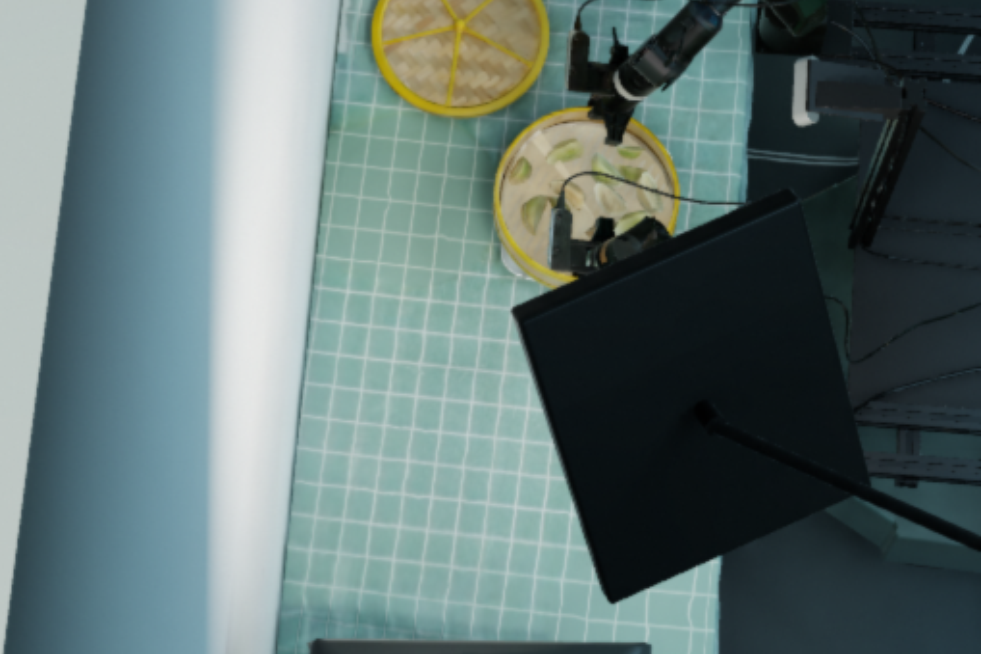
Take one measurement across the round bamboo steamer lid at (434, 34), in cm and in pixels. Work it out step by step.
Physical size ≈ 25.8 cm
Endpoints: (371, 34), (548, 34)
Apparent size = 548 − 371 = 177 px
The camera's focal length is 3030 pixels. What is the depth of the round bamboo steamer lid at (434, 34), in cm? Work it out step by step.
Depth = focal length × physical size / apparent size = 3030 × 25.8 / 177 = 441.7 cm
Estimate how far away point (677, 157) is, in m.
4.365
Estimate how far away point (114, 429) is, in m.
2.482
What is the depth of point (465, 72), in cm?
438.8
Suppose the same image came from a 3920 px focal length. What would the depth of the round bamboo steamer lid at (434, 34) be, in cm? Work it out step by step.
Depth = focal length × physical size / apparent size = 3920 × 25.8 / 177 = 571.4 cm
